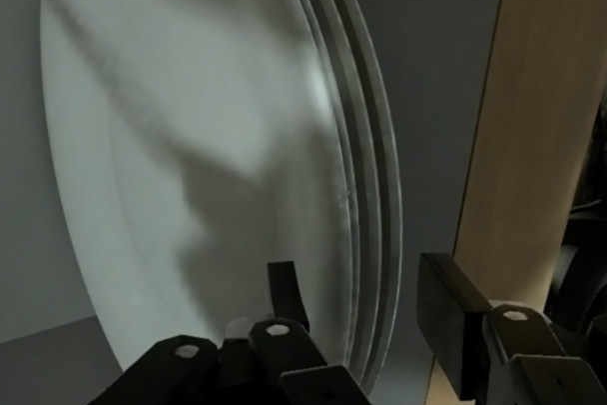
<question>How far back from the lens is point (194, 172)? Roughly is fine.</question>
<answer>Approximately 26 cm.</answer>
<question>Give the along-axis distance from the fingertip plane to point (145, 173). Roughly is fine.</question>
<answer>About 15 cm along the axis.</answer>
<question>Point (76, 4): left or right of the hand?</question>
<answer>Pretty sure it's left.</answer>
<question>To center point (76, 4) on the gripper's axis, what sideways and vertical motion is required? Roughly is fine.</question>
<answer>Go 11 cm left and 7 cm up.</answer>
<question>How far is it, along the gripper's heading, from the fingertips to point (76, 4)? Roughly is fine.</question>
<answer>18 cm from the fingertips.</answer>
